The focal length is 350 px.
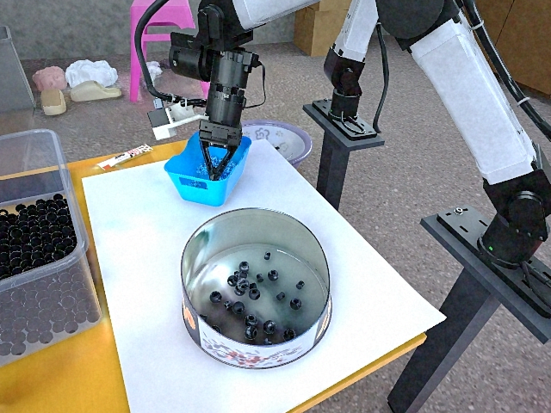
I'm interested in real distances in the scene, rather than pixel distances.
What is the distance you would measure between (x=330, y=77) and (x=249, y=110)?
4.190ft

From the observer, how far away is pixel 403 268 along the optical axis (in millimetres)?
1159

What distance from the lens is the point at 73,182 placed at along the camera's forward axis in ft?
2.10

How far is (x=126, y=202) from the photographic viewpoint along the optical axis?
23.34 inches

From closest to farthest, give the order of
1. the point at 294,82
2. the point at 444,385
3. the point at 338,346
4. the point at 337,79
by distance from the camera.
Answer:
1. the point at 338,346
2. the point at 337,79
3. the point at 444,385
4. the point at 294,82

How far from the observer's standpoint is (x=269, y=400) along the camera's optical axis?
358mm

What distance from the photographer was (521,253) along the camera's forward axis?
0.46 metres

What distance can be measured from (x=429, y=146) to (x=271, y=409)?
1.69 meters

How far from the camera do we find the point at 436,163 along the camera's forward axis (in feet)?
5.40

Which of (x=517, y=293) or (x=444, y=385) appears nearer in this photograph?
(x=517, y=293)

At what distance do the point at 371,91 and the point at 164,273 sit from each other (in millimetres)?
2089

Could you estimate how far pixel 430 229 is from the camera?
1.799ft

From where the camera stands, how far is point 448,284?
112.0 cm

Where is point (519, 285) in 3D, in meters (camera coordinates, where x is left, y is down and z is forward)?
(-0.316, 0.102, 0.450)

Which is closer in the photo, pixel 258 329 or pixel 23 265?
pixel 258 329

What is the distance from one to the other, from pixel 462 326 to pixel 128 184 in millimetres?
617

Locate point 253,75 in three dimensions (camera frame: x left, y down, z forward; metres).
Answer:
(0.149, -0.888, 2.352)
